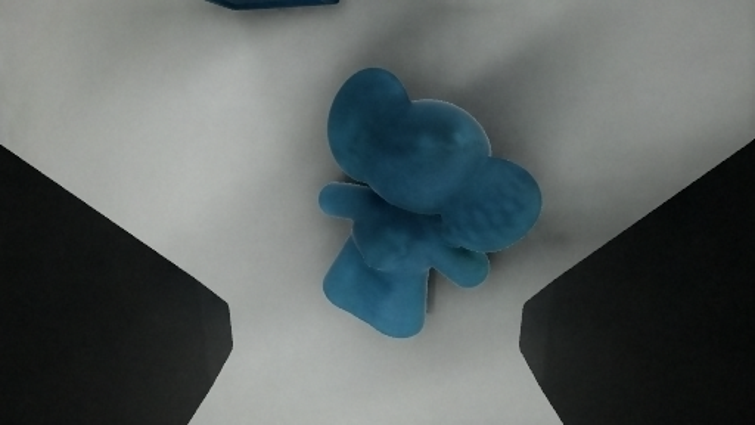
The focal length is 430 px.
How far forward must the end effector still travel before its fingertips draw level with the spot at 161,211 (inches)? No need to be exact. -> approx. 5 in
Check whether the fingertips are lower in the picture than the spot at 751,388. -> no
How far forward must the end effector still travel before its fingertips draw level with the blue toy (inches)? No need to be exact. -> approx. 2 in
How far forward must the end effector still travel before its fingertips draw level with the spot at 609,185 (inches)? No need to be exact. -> approx. 2 in
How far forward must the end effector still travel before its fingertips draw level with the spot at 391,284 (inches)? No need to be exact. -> approx. 2 in
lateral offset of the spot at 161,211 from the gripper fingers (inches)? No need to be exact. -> left: 5 in
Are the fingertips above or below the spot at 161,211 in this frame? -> below
